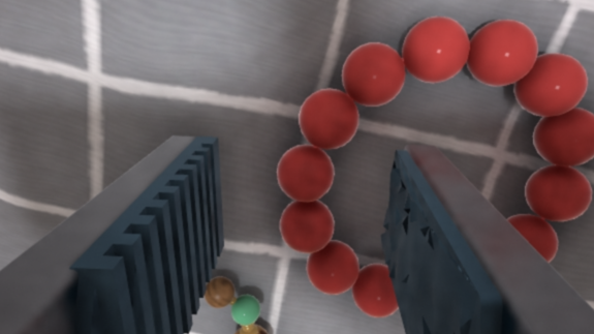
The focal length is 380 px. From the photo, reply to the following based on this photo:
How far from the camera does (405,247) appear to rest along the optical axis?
0.060 metres

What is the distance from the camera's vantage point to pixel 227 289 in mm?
101

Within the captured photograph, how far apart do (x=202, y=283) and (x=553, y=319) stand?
52mm

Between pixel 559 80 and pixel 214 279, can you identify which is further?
pixel 214 279

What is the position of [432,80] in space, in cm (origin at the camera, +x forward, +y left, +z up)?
(7.9, -2.8, 1.8)

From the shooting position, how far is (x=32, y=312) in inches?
1.22

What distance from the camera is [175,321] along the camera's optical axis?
53mm

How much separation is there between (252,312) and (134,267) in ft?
0.224

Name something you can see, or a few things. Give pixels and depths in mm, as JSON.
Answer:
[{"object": "red bead bracelet", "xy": [562, 122], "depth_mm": 81}]

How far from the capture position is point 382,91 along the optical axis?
7.8 cm

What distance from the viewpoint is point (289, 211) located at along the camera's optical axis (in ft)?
0.298

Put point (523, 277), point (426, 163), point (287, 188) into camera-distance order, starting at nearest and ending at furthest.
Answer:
point (523, 277)
point (426, 163)
point (287, 188)

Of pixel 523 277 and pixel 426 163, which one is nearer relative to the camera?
pixel 523 277

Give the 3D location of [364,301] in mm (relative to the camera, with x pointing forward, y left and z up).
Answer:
(95, -17, -33)

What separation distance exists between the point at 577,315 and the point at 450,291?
0.011 metres

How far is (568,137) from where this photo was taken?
0.262 feet

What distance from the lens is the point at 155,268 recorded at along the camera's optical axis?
45 millimetres

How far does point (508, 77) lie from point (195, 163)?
0.206 feet
